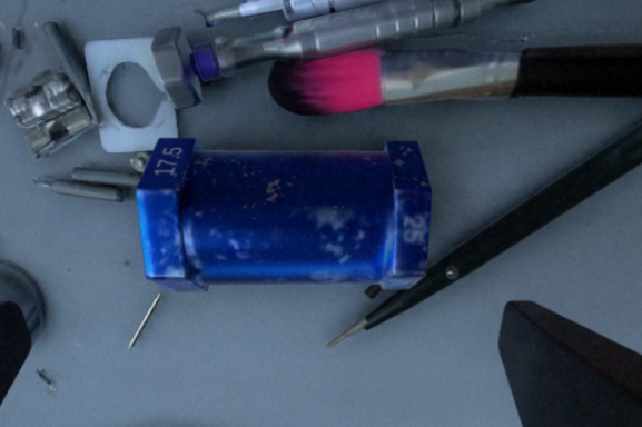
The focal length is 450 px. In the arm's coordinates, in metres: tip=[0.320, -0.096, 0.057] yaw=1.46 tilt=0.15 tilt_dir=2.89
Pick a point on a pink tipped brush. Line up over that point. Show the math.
Pink tipped brush: pixel (506, 76)
Spot straight below the gripper: (280, 267)
Error right in the picture ~ 0.062 m
Error up in the picture ~ 0.048 m
Picture right, in the arm's axes = (cos(yaw), sin(yaw)) = (cos(1.46), sin(1.46)) = (0.111, 0.994)
Picture up, in the arm's axes = (-sin(yaw), cos(yaw)) = (-0.994, 0.111)
Move = error right * picture right + error up * picture up = 0.062 * (0.111, 0.994) + 0.048 * (-0.994, 0.111) = (-0.041, 0.067) m
Target = tip + move = (0.320, -0.096) + (-0.041, 0.067) = (0.279, -0.029) m
Distance to move = sqrt((-0.041)**2 + 0.067**2) = 0.079 m
Lined up to begin with (within 0.02 m)? 0.079 >= 0.02, so no
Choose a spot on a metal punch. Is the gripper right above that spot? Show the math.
Metal punch: pixel (135, 178)
Spot straight below the gripper: (280, 267)
Error right in the picture ~ -0.047 m
Error up in the picture ~ 0.019 m
Picture right, in the arm's axes = (cos(yaw), sin(yaw)) = (cos(1.46), sin(1.46)) = (0.111, 0.994)
Picture up, in the arm's axes = (-sin(yaw), cos(yaw)) = (-0.994, 0.111)
Move = error right * picture right + error up * picture up = -0.047 * (0.111, 0.994) + 0.019 * (-0.994, 0.111) = (-0.024, -0.045) m
Target = tip + move = (0.320, -0.096) + (-0.024, -0.045) = (0.296, -0.141) m
Distance to move = sqrt((-0.024)**2 + (-0.045)**2) = 0.051 m
Lined up (within 0.02 m)? 0.051 >= 0.02, so no
